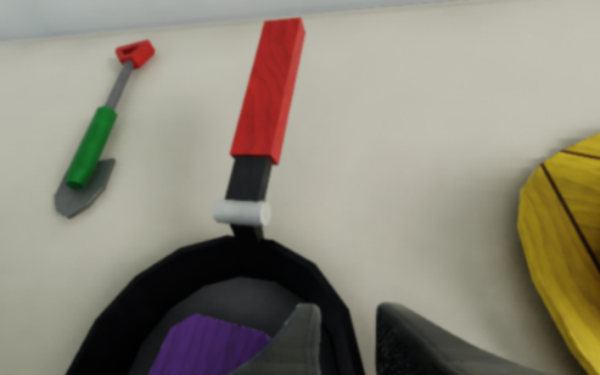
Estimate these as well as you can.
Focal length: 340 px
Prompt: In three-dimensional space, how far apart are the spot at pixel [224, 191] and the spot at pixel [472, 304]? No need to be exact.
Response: about 13 centimeters

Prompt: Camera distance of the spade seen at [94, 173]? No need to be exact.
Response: about 22 centimeters

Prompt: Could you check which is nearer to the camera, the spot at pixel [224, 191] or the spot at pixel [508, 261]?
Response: the spot at pixel [508, 261]

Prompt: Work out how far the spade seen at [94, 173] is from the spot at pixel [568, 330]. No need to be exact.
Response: about 24 centimeters

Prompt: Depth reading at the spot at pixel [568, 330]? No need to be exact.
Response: about 10 centimeters

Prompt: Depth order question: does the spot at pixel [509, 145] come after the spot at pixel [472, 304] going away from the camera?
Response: yep

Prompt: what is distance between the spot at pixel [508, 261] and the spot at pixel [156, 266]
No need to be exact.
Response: about 14 centimeters

